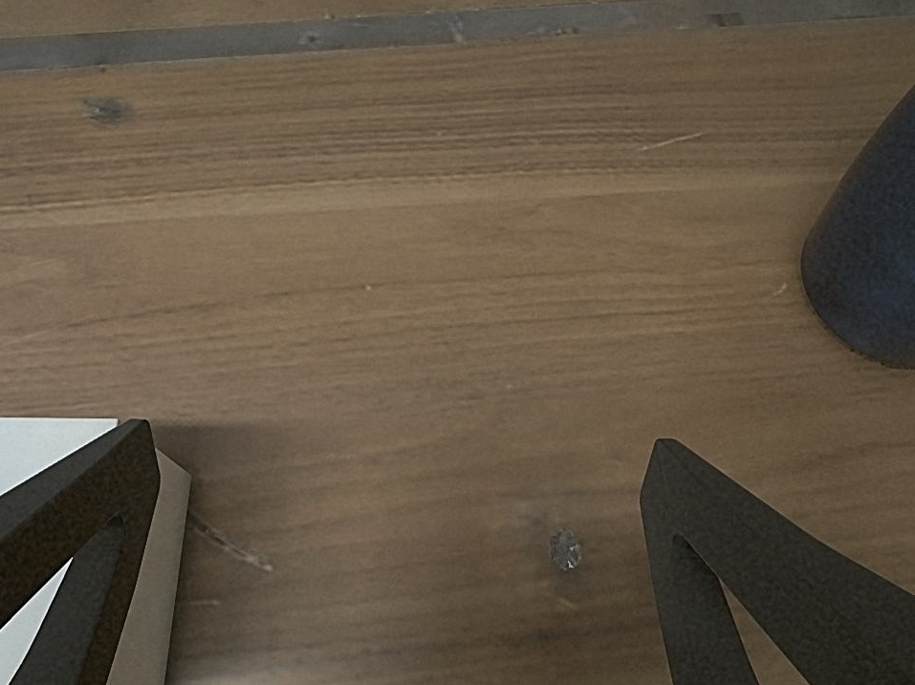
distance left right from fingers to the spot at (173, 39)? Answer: left 4.0 inches
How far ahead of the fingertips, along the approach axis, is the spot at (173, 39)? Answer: ~9.0 inches
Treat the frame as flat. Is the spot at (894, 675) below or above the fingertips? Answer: below
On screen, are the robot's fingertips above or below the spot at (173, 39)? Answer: below
